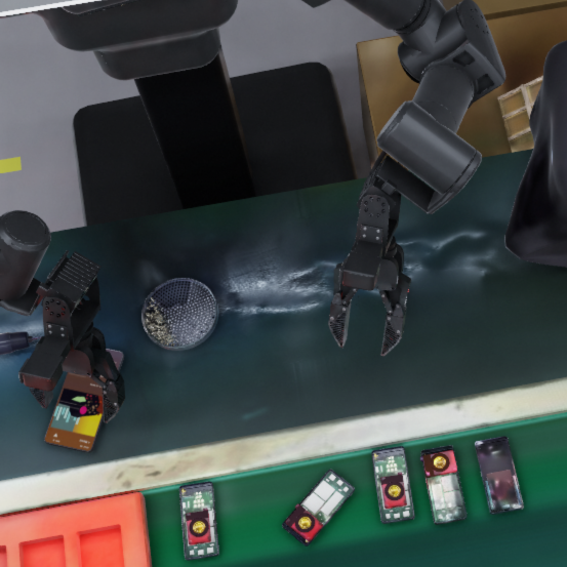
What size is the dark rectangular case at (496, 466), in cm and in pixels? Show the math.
Actual size: about 11.3 cm
Edge pixels: (490, 438), (507, 512)
Size in the image = sqrt((507 - 490)^2 + (512 - 438)^2) = 76 px
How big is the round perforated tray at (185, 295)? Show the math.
Actual size: about 12.1 cm
Edge pixels: (141, 314), (218, 314)
Size in the image = 218 - 141 = 77 px
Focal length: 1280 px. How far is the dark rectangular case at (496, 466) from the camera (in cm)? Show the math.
Distance = focal length * actual size / size in the image = 1280 * 11.3 / 76 = 190.3 cm
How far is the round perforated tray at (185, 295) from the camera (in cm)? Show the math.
Distance = focal length * actual size / size in the image = 1280 * 12.1 / 77 = 201.1 cm
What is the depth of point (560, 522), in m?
1.878
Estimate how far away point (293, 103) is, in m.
2.743
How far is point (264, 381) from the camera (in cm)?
196.6
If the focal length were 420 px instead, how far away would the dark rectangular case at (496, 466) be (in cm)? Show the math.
Distance = focal length * actual size / size in the image = 420 * 11.3 / 76 = 62.4 cm
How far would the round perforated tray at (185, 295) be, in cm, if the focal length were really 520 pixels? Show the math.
Distance = focal length * actual size / size in the image = 520 * 12.1 / 77 = 81.7 cm
